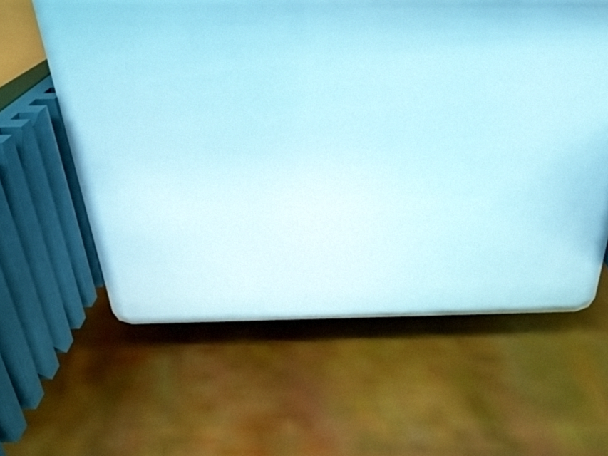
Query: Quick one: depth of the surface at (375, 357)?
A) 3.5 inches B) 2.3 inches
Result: A
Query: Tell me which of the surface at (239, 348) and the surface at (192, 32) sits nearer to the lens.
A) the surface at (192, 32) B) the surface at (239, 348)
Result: A
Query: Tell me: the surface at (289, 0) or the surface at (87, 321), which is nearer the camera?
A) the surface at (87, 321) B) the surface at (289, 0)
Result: B
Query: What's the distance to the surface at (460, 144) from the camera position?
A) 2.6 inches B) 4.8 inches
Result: A
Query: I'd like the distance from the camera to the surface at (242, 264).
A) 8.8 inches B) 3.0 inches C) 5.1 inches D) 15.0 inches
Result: B
